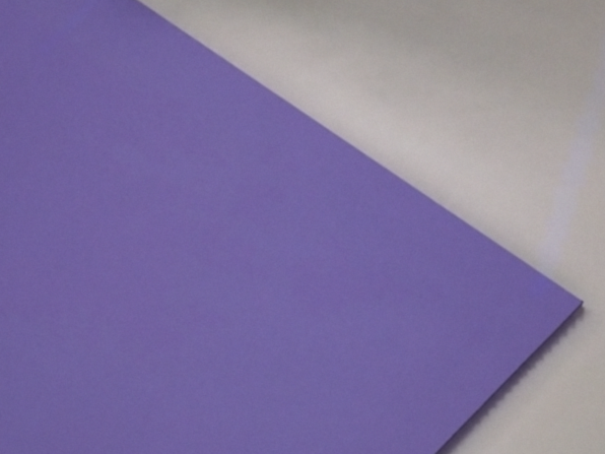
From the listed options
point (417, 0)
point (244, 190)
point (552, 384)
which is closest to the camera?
point (552, 384)

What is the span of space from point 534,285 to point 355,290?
3.3 cm

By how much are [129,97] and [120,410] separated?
8.6 cm

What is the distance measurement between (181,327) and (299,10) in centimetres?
10.5

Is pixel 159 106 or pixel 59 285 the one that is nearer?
pixel 59 285

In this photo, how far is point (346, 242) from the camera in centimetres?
15.3

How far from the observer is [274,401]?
13.2cm

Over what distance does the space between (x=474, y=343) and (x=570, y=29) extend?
3.84 inches

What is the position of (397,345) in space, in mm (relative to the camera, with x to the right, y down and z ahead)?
(17, 21, 137)

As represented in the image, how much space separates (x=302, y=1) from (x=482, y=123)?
6.8 centimetres

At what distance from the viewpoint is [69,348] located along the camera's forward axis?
0.469 feet

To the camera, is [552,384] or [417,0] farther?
[417,0]

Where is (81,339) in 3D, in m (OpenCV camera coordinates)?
(-0.043, 0.022, 0.144)

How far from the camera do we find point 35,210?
16.6 cm

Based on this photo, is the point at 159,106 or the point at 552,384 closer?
the point at 552,384

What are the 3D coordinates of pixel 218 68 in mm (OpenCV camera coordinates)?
(-22, -41, 191)

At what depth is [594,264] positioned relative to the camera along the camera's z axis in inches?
5.83

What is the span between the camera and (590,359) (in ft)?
0.45

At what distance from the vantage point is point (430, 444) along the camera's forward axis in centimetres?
12.5

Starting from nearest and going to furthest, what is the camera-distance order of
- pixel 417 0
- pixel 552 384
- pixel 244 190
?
pixel 552 384
pixel 244 190
pixel 417 0

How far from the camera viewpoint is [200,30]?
20.7cm

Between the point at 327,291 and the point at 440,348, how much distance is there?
2.4 centimetres

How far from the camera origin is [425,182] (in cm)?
16.5
